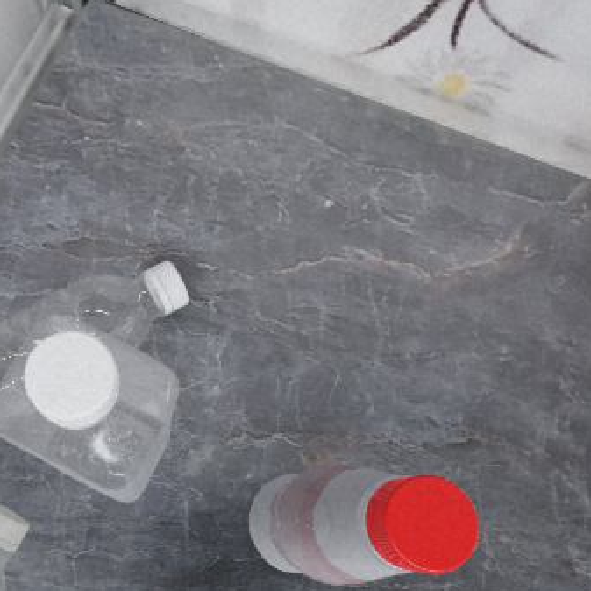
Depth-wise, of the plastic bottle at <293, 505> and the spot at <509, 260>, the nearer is the plastic bottle at <293, 505>.
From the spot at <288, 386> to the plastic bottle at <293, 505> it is 13.9 cm.
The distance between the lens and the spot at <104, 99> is 44.9 cm.
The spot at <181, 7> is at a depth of 51.3 cm.
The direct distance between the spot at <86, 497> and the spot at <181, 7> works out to 39.2 cm.
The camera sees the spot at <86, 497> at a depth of 34.7 cm.
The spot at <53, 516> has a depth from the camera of 33.8 cm.
